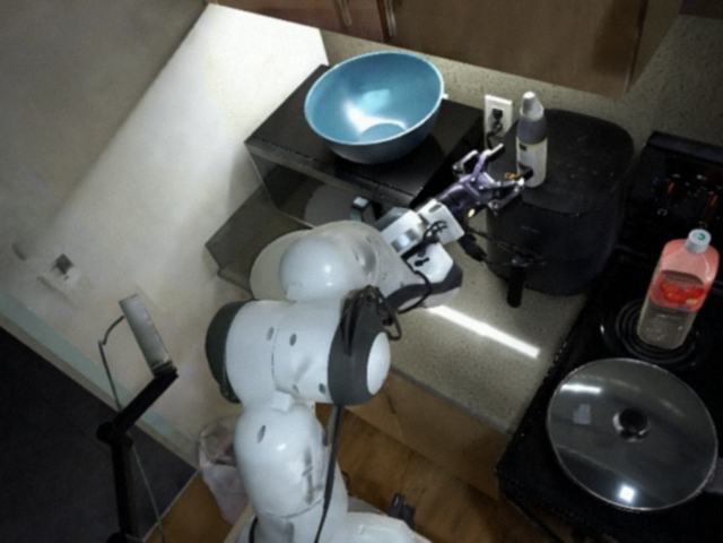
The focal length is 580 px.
Where along the depth axis is the blue bowl located at column 376, row 105, counting from the camera?
=> 4.4 ft
Depth order question: does the spot at pixel column 542, row 167 come after the round cookware located at column 632, row 465 going away from the camera? (yes/no)
=> yes
Tell me how far it is between the round cookware located at column 632, row 465 and the large clear bottle located at column 679, row 304.
=> 0.9 ft
